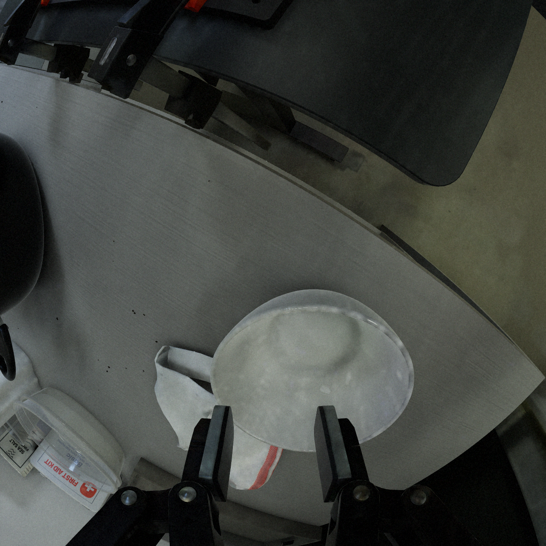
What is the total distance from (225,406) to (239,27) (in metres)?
0.20

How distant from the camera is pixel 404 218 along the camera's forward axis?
102.3cm

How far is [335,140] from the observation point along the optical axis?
0.96m

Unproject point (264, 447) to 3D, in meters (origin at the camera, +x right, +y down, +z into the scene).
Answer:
(-0.010, 0.193, 0.256)

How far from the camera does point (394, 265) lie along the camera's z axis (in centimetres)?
19.5

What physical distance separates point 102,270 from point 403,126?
28.7 centimetres

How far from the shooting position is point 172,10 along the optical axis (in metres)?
0.10

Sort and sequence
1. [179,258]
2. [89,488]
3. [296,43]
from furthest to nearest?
1. [89,488]
2. [179,258]
3. [296,43]

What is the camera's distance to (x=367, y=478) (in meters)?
0.07

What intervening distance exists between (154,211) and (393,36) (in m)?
0.22

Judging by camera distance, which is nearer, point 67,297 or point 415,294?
point 415,294

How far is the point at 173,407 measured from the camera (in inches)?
9.95

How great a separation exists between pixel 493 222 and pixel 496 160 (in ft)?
0.94

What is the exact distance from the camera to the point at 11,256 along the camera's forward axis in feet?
0.61

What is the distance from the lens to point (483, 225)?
3.142 ft

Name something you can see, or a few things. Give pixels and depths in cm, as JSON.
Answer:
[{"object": "clear plastic round container", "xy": [105, 442], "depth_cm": 34.0}, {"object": "white bowl", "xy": [270, 383], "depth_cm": 21.5}]

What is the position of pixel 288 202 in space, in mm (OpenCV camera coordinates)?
(11, -51, 192)

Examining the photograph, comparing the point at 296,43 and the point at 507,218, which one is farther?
the point at 507,218
